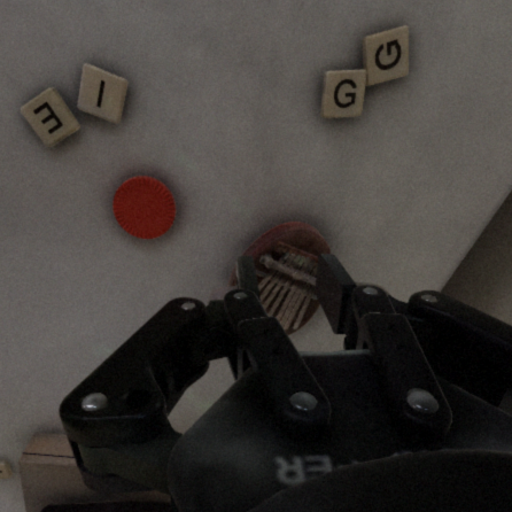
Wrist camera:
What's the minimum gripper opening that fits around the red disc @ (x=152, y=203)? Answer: Roughly 3.3 cm.
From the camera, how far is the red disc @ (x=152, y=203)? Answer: Approximately 19.1 cm.
